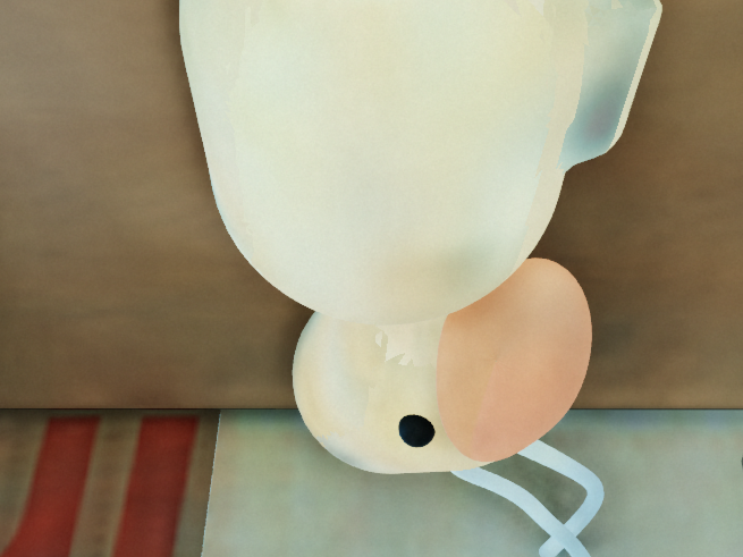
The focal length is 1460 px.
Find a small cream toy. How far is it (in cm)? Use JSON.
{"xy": [361, 30], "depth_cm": 9.1}
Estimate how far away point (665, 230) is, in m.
0.142
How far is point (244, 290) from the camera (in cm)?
14.9
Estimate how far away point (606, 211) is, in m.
0.140
